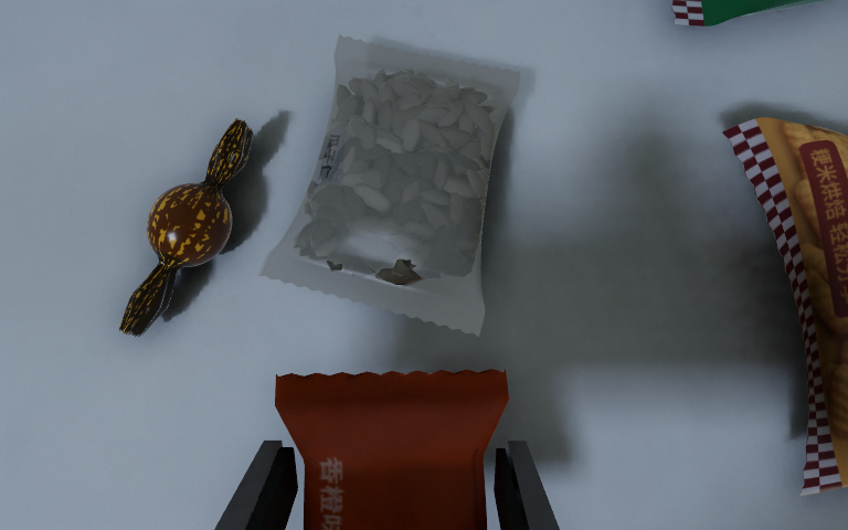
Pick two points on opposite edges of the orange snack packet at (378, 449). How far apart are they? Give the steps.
Physical size ≈ 4.0 cm
Endpoints: (297, 449), (486, 449)
Apparent size = 486 − 297 = 189 px
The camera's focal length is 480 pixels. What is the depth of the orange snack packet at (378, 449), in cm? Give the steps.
Depth = focal length × physical size ÷ apparent size = 480 × 4.0 ÷ 189 = 10.2 cm
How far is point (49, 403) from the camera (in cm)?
15.6
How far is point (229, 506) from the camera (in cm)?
9.1
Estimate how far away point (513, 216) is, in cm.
16.9
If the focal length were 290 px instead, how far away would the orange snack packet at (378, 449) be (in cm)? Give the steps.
Depth = focal length × physical size ÷ apparent size = 290 × 4.0 ÷ 189 = 6.1 cm
